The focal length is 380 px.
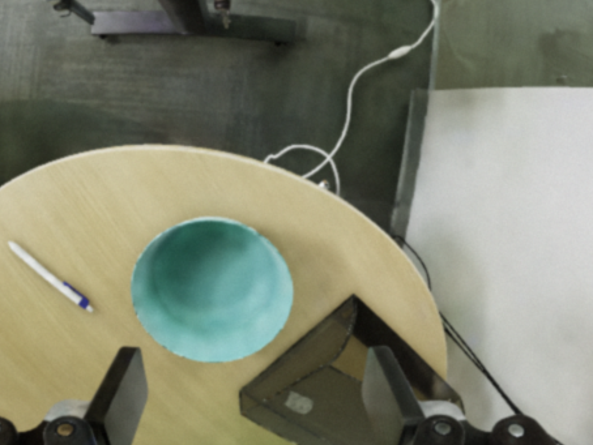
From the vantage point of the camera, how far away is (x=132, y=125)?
41.12 inches

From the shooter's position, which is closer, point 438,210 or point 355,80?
point 438,210

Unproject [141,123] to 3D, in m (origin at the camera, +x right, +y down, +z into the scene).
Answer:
(-0.466, -0.301, 1.048)

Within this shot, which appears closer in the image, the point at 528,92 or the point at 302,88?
the point at 528,92

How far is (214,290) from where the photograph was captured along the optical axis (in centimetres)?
43.8

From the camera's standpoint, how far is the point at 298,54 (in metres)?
1.069

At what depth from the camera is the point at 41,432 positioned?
68 millimetres

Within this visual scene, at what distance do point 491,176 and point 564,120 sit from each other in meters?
0.244

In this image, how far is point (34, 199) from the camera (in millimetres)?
376

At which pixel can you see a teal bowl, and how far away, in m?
(180, 298), 0.432 m

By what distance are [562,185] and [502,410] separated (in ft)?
1.512

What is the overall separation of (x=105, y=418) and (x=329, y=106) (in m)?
1.142

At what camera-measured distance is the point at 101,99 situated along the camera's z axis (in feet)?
3.288

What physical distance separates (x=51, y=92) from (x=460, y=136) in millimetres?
1216

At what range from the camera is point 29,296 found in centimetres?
40.9

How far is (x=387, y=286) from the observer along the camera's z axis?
1.598 ft

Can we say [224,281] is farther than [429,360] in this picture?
No

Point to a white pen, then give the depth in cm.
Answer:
(60,285), 40.3 cm

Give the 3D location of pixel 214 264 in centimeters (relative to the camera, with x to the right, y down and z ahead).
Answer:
(-9.4, 4.9, 42.9)
